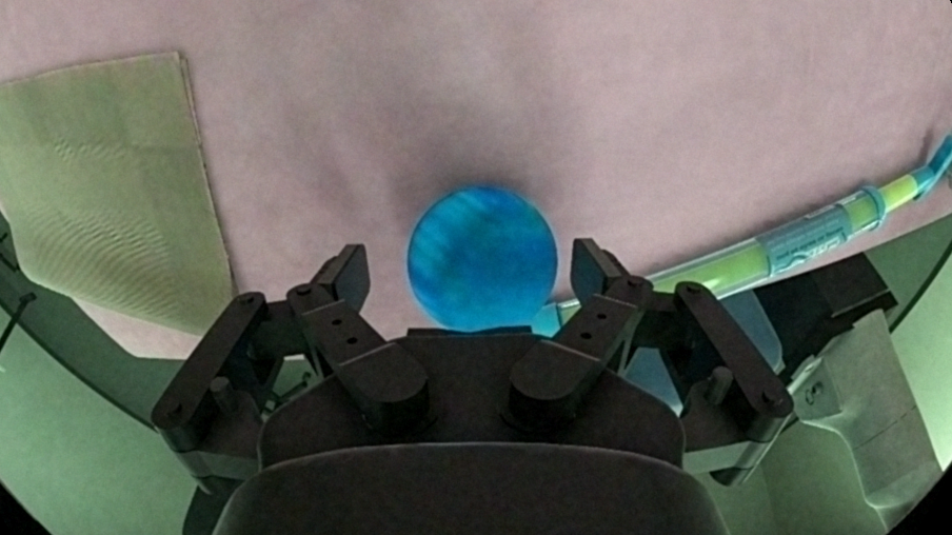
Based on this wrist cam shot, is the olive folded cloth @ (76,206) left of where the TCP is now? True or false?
True.
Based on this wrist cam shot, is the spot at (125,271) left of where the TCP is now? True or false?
True.
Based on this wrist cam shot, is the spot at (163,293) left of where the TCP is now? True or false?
True.
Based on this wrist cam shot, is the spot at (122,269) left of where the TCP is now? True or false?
True.
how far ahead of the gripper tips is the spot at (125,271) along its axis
About 3.0 cm.
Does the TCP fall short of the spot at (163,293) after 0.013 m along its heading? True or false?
True.
